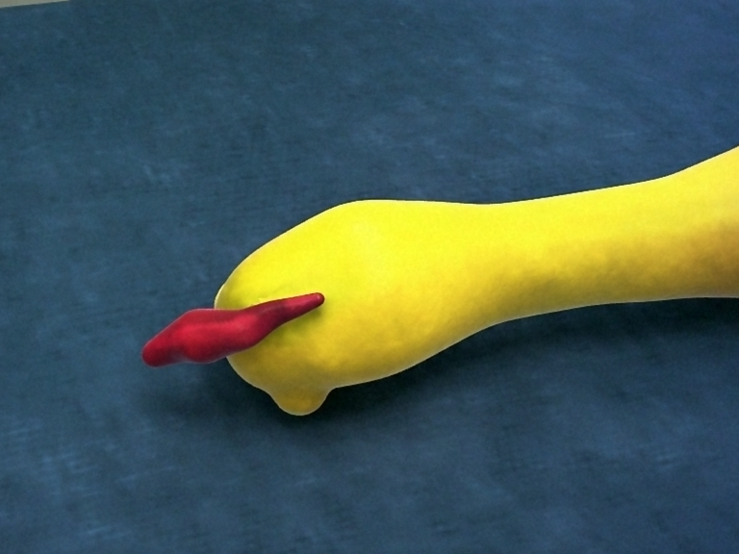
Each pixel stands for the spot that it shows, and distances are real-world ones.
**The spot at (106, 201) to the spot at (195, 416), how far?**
approximately 8.3 cm

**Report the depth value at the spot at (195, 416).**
approximately 23.4 cm

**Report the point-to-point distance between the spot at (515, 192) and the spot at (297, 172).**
approximately 6.0 cm

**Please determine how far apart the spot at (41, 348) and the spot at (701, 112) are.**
approximately 21.1 cm

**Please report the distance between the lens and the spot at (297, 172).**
approximately 30.8 cm

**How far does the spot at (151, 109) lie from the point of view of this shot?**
approximately 33.1 cm

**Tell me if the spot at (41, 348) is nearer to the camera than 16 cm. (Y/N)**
N

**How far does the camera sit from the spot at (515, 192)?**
approximately 30.5 cm

